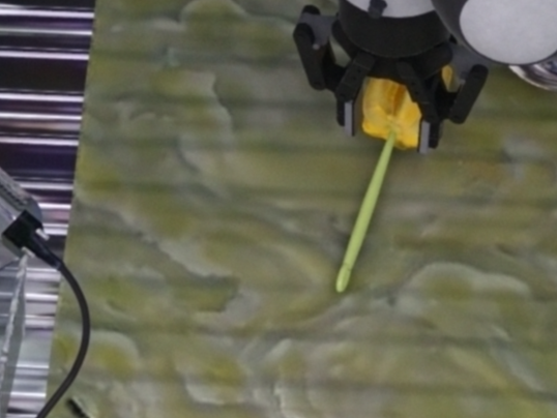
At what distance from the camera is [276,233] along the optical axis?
6.309 feet

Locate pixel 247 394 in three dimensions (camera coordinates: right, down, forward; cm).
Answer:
(-2.1, 12.8, 184.7)

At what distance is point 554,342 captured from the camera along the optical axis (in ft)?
6.117

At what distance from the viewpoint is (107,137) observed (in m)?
1.976

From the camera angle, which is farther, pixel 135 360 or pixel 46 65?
pixel 46 65

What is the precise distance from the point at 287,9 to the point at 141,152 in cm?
17.1

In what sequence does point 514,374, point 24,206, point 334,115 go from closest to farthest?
point 24,206 → point 514,374 → point 334,115

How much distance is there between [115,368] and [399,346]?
0.651 feet

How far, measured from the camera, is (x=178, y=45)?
2.023m

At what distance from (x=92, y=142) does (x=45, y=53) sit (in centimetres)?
10.1

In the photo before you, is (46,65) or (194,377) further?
(46,65)

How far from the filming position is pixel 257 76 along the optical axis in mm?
2004

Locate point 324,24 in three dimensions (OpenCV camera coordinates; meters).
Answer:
(0.031, -0.124, 1.795)

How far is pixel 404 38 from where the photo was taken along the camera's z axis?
1734 millimetres

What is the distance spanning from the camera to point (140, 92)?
6.557 ft

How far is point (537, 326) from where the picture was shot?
1.873 m

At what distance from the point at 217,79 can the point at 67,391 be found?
0.288 metres

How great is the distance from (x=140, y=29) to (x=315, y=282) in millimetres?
267

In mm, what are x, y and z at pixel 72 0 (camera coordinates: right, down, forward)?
(-158, -160, 2052)

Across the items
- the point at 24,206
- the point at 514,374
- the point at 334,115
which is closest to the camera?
the point at 24,206

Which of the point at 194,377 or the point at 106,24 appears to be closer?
the point at 194,377

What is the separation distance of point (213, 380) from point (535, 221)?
26.4cm

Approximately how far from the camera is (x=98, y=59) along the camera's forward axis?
2017 millimetres
